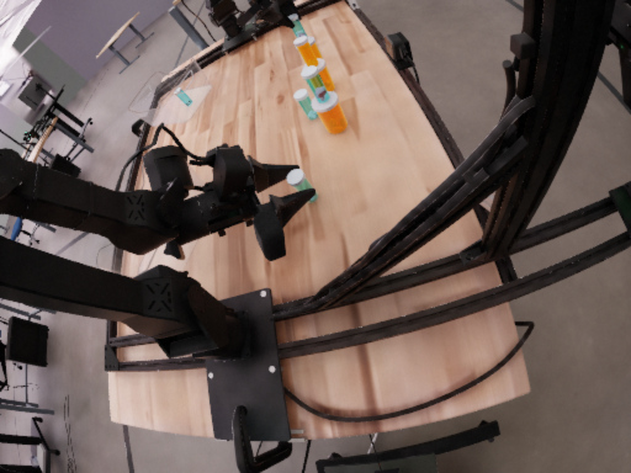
Q: From the camera's viewpoint, is the teal medicine bottle at (317, 80) closer in than the clear plastic bin at (170, 100)? (yes/no)
A: Yes
Q: Can you tell me which is farther away, the spot at (277, 129) or the large orange medicine bottle at (334, 118)?
A: The spot at (277, 129) lies farther out.
Q: What's the camera depth reading for the spot at (107, 356)? Report lengths in millimeters.
A: Estimated at 491 mm.
Q: Camera distance of the spot at (376, 70)? Report lengths in millimeters.
A: I'd say 526 mm.
